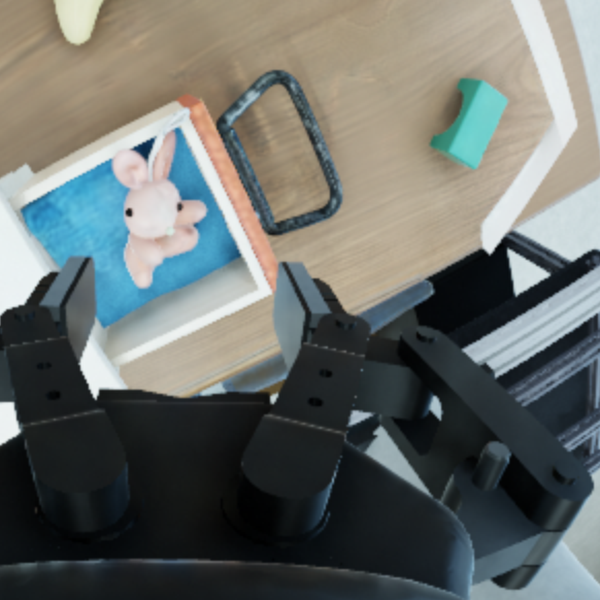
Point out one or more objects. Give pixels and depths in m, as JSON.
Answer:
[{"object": "drawer", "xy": [234, 279], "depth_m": 0.309}, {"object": "green arch block", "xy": [475, 124], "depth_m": 0.341}, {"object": "pink bunny toy", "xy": [159, 229], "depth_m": 0.251}]

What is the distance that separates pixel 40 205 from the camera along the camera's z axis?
0.249 meters

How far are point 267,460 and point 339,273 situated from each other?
33.5cm

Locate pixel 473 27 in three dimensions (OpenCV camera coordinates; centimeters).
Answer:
(14.1, -20.1, 34.1)

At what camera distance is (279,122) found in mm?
334

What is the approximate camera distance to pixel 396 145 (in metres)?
0.364

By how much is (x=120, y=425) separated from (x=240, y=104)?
0.791ft

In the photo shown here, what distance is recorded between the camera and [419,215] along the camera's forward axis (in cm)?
39.2

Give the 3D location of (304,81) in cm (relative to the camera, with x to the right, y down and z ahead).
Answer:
(0.7, -14.6, 32.6)

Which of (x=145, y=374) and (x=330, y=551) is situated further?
(x=145, y=374)

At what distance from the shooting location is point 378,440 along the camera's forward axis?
43.5 centimetres

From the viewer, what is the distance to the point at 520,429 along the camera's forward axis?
87mm

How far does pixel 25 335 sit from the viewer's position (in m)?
0.094

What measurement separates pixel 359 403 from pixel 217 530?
0.063m

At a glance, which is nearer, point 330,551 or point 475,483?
point 330,551

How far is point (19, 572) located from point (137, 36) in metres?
0.327

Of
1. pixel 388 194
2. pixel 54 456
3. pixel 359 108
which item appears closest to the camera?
pixel 54 456

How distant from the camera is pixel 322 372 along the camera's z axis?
0.090 meters
